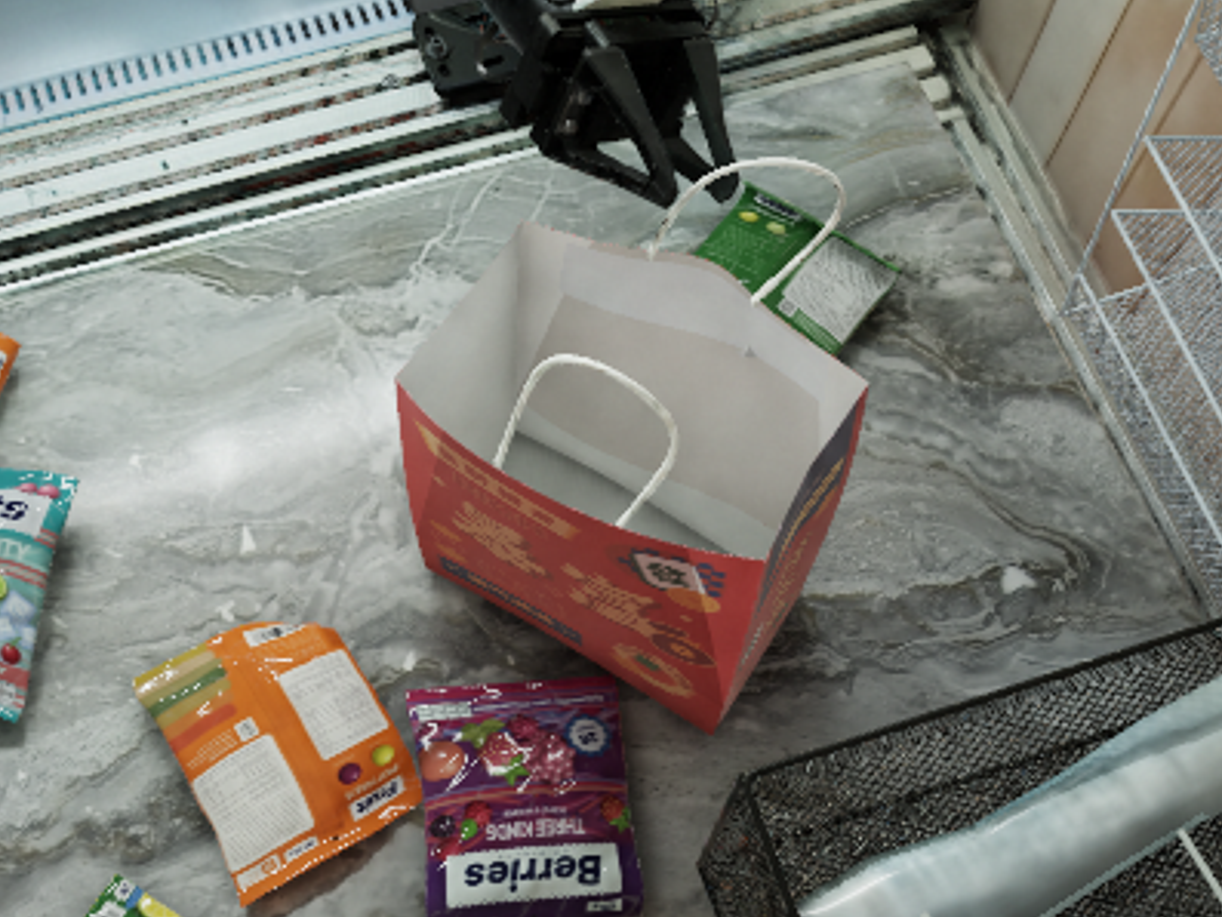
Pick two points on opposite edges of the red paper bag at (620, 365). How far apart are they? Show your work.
True size: about 22.0 cm
Edge pixels: (477, 281), (841, 495)
Size in pixels = sqrt((841 - 477)^2 + (495 - 281)^2) = 422 px
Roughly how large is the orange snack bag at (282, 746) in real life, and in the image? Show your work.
True size: about 15.0 cm
Edge pixels: (225, 631), (336, 852)
Size in pixels = sqrt((336 - 225)^2 + (852 - 631)^2) = 247 px
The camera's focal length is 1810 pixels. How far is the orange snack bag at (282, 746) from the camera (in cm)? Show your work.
Distance = focal length * true size / size in pixels = 1810 * 15.0 / 247 = 109.9 cm
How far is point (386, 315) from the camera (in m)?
1.22
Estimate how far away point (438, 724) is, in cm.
107.6
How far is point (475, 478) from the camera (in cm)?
91.2
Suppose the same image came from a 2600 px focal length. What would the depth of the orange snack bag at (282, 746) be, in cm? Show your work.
Distance = focal length * true size / size in pixels = 2600 * 15.0 / 247 = 157.9 cm
